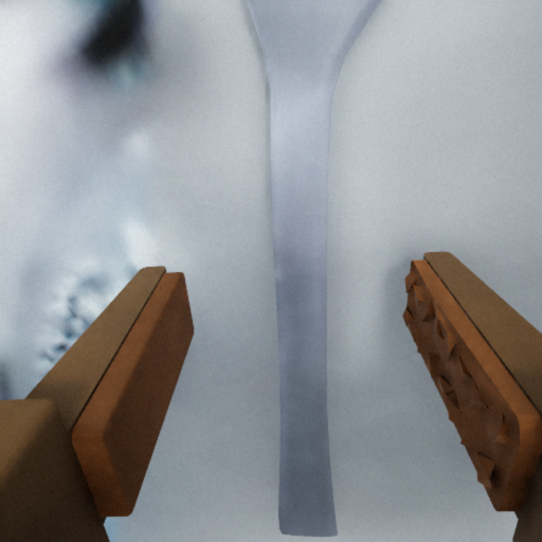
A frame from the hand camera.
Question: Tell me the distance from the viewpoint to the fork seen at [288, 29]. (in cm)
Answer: 6.0

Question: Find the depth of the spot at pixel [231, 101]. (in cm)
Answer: 7.2

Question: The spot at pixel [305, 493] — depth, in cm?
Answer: 10.1

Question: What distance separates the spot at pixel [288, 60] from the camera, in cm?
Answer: 6.1

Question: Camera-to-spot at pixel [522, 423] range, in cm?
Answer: 3.6

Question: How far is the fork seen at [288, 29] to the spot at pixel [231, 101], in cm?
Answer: 1.6

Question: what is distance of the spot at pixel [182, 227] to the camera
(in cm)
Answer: 8.1

